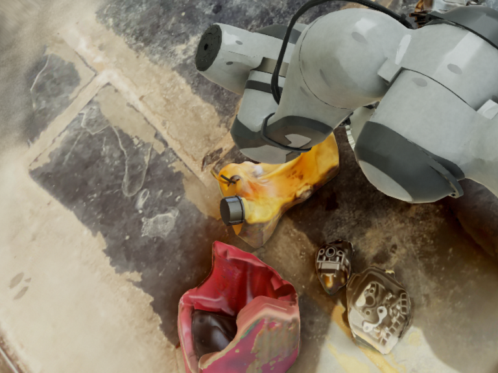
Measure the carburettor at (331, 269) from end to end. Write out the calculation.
Physical span ≈ 8.9 cm
Edge pixels: (328, 293), (336, 239)
Span in the image = √((336 − 328)² + (293 − 239)²) = 55 px
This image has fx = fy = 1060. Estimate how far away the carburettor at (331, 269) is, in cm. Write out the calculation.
Distance from the camera = focal length × physical span ÷ span in the image = 1060 × 8.9 ÷ 55 = 171.5 cm
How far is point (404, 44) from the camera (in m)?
1.089
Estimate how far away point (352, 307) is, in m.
1.648
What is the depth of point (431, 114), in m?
1.033
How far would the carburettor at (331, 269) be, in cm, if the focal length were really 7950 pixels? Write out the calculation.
Distance from the camera = focal length × physical span ÷ span in the image = 7950 × 8.9 ÷ 55 = 1286.5 cm
